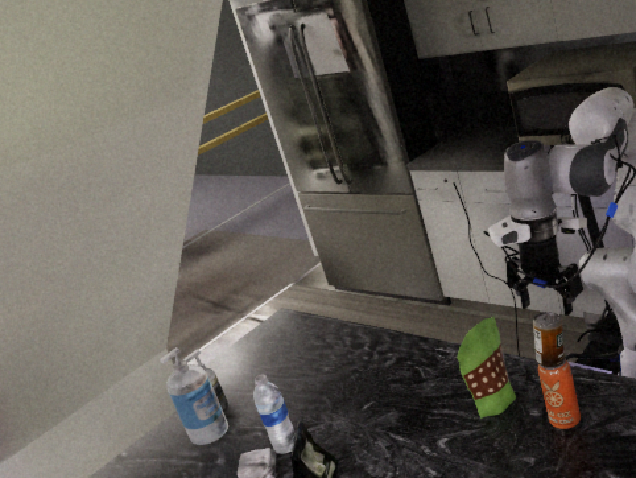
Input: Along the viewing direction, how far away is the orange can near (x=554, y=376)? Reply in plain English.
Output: The distance between the lens and the orange can near (x=554, y=376) is 1.53 m.
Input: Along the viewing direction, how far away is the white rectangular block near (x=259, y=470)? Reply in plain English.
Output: The distance between the lens and the white rectangular block near (x=259, y=470) is 1.74 m.
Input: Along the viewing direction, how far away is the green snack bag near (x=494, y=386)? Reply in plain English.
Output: The distance between the lens and the green snack bag near (x=494, y=386) is 1.68 m.
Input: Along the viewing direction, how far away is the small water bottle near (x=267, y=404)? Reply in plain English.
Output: The distance between the lens and the small water bottle near (x=267, y=404) is 1.76 m.
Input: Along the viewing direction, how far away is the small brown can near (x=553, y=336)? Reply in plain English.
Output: The distance between the lens and the small brown can near (x=553, y=336) is 1.50 m.
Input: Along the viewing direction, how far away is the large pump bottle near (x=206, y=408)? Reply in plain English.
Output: The distance between the lens and the large pump bottle near (x=206, y=408) is 1.92 m.
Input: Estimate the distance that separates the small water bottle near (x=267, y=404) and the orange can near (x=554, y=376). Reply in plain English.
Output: The estimated distance from the orange can near (x=554, y=376) to the small water bottle near (x=267, y=404) is 0.65 m.
